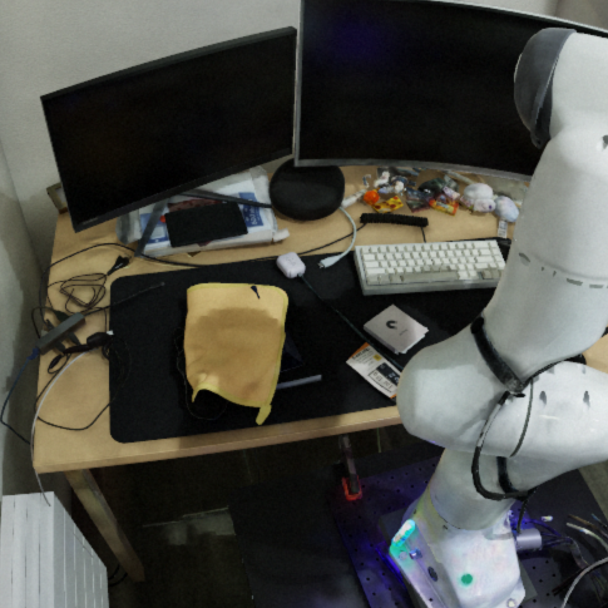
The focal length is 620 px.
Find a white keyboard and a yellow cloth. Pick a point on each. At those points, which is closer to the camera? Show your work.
White keyboard: pixel (415, 268), depth ≈ 123.8 cm
Yellow cloth: pixel (233, 326), depth ≈ 108.6 cm
Compare the depths: 108.6 < 123.8
Closer: yellow cloth
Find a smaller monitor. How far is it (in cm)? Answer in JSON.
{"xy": [102, 129], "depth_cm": 105.9}
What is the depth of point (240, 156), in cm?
129.8
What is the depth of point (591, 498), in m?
0.958
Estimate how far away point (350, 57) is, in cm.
119.0
